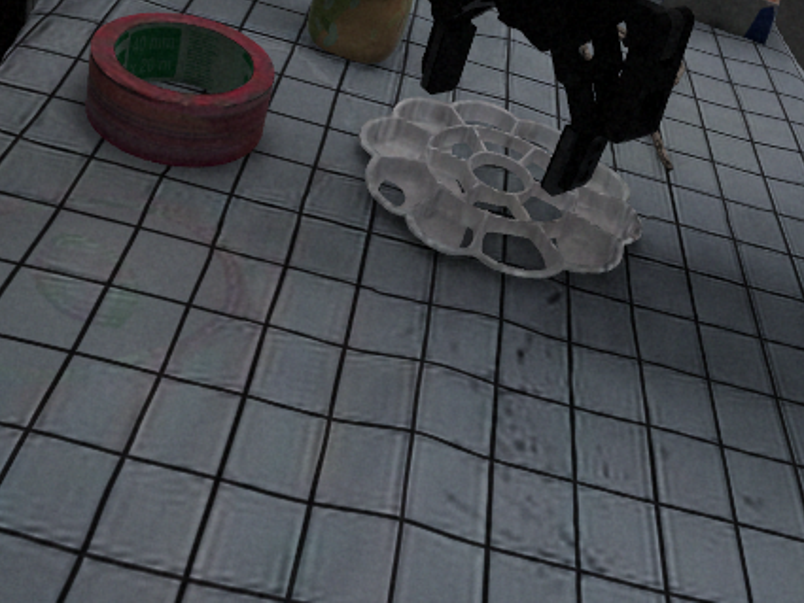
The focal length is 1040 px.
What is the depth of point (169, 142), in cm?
56.7
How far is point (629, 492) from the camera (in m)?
0.473
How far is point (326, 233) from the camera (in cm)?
56.6
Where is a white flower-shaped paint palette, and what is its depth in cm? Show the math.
Position in the image: (424, 135)
Edge pixels: (359, 142), (640, 236)
Apparent size = sqrt((640 - 359)^2 + (236 - 142)^2) = 296 px
True size: about 17.7 cm
Distance = focal length * true size / apparent size = 1040 * 17.7 / 296 = 62.2 cm
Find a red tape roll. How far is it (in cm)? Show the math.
Position in the image: (176, 42)
Edge pixels: (89, 75), (268, 105)
Apparent size = sqrt((268 - 89)^2 + (105 - 75)^2) = 181 px
True size: about 9.9 cm
Distance = focal length * true size / apparent size = 1040 * 9.9 / 181 = 56.9 cm
